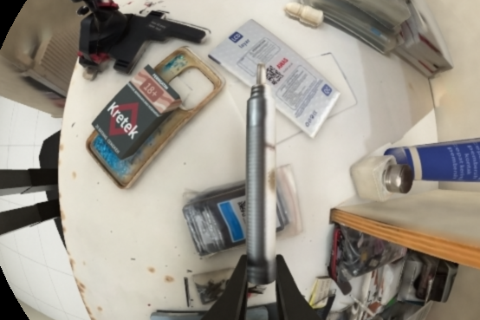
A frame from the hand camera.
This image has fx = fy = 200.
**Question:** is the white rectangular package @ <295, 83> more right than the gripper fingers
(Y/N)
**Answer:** Y

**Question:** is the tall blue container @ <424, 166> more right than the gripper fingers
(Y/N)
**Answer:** Y

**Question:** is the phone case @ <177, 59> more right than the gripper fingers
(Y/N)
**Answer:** N

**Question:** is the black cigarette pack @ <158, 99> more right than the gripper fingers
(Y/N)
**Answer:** N

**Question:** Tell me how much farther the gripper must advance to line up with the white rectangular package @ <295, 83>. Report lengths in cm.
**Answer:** Approximately 18.8 cm.

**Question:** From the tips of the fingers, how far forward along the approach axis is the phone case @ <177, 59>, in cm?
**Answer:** That'd be 17.0 cm.

